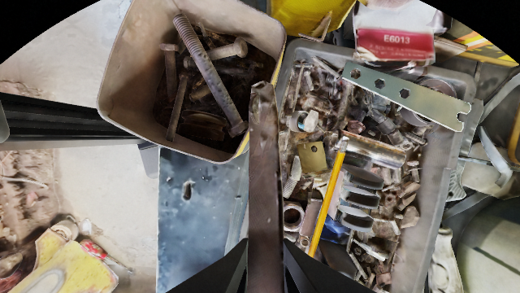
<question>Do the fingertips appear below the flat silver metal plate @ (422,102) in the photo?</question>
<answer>yes</answer>
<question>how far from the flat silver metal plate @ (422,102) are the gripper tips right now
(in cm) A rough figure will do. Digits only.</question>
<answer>24</answer>
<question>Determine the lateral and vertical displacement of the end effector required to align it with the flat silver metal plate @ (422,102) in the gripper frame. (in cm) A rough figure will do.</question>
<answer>18 right; 9 up</answer>
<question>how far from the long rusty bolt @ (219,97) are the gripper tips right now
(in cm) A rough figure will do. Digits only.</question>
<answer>15</answer>
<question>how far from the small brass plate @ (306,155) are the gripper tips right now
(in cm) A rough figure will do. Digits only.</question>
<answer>15</answer>
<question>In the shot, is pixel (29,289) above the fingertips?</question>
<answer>no</answer>
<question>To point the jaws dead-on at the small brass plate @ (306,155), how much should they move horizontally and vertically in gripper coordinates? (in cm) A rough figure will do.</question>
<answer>6 right; 3 up</answer>
